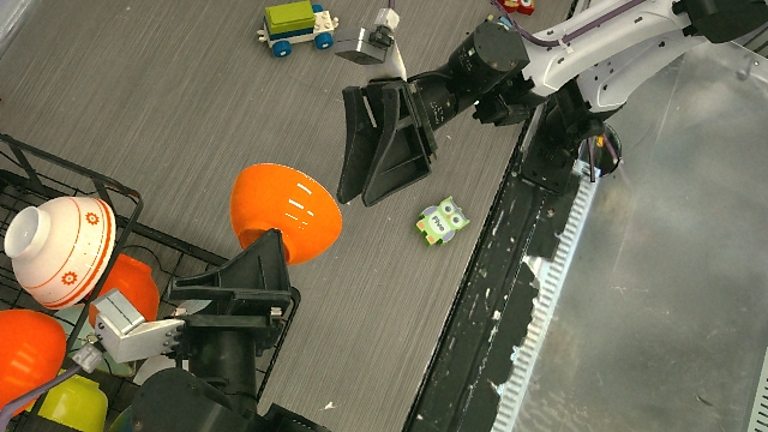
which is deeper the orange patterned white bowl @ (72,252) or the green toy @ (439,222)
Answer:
green toy
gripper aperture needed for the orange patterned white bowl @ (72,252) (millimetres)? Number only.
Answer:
97
